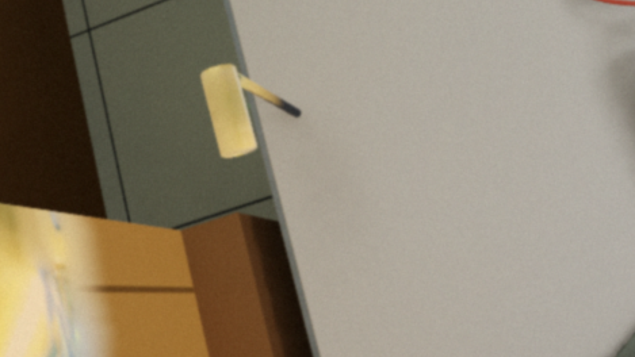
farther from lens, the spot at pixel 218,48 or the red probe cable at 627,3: The spot at pixel 218,48.
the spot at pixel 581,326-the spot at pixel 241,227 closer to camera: The spot at pixel 581,326.
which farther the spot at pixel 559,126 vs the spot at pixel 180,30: The spot at pixel 180,30.
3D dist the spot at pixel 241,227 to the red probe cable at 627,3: 32.2 cm.
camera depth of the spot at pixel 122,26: 162.8 cm.
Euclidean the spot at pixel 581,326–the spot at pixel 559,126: 13.4 cm.
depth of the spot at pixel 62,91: 157.6 cm.
